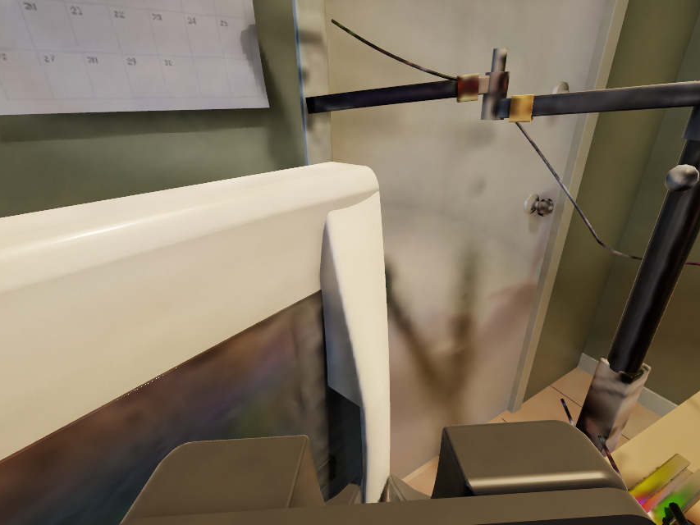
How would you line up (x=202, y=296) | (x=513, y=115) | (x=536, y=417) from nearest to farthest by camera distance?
(x=202, y=296), (x=513, y=115), (x=536, y=417)

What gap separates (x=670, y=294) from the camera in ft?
1.206

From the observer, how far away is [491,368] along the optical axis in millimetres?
1269

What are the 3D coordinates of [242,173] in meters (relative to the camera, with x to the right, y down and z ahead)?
(-0.173, -0.145, 0.568)

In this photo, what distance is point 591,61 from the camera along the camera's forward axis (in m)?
0.899

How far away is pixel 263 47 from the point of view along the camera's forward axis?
0.515 m

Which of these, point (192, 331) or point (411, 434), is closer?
point (192, 331)

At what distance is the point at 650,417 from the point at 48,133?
211.7cm

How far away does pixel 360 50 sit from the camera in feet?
1.959

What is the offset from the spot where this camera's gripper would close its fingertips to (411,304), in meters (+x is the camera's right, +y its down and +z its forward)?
(0.160, 0.022, 0.767)

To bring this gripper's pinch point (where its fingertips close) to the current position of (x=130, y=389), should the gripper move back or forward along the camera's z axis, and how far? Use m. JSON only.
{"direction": "back", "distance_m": 0.068}

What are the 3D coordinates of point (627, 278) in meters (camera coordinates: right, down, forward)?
(1.228, 0.071, 1.410)

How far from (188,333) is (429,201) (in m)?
0.777

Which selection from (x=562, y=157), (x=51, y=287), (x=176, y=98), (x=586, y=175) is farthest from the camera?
(x=586, y=175)

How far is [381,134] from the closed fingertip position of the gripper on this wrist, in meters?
0.642

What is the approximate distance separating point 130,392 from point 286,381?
4.3 centimetres

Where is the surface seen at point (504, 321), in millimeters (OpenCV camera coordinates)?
(562, 215, 1185)

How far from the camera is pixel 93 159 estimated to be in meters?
0.475

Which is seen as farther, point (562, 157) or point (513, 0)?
point (562, 157)

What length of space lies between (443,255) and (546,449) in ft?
2.911

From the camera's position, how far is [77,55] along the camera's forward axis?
0.418m

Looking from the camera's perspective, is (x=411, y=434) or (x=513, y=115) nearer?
(x=513, y=115)

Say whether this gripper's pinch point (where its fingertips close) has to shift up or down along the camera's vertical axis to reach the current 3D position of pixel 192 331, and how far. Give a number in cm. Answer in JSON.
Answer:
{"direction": "up", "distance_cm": 7.7}

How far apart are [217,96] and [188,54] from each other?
0.185 ft

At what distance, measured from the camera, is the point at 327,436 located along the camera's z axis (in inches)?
5.03

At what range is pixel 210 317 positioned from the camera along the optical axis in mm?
83

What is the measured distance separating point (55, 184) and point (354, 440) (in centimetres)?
52.9
